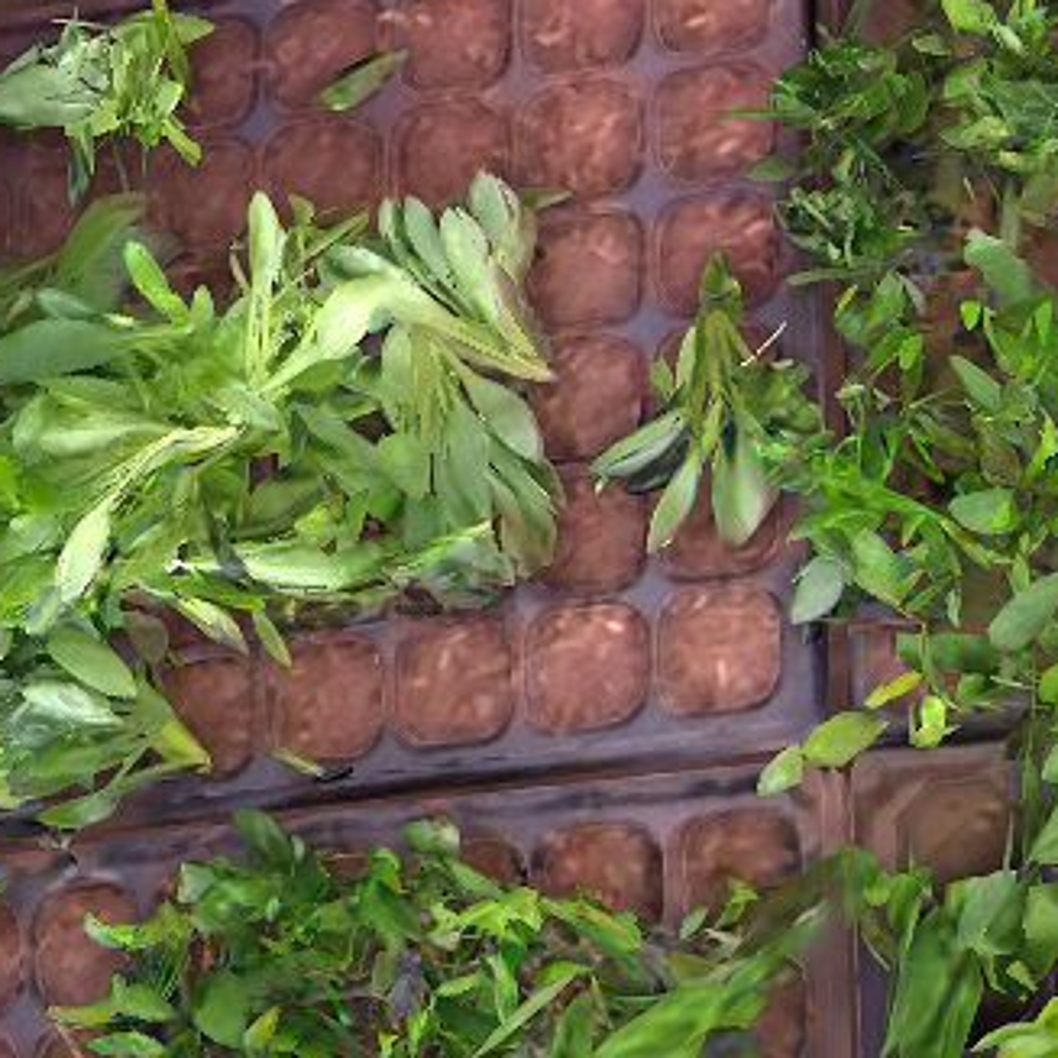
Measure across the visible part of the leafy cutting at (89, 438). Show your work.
Physical size ≈ 5.5 cm
Endpoints: (37, 379), (155, 514)
Size in pixels = sqrt((155 - 37)^2 + (514 - 379)^2) = 179 px
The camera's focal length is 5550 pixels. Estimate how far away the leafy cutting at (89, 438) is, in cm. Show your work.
Distance = focal length * physical size / size in pixels = 5550 * 5.5 / 179 = 170.5 cm
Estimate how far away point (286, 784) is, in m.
1.683
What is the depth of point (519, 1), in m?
1.736
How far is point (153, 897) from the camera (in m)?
1.695
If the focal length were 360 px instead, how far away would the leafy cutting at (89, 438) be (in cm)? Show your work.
Distance = focal length * physical size / size in pixels = 360 * 5.5 / 179 = 11.1 cm
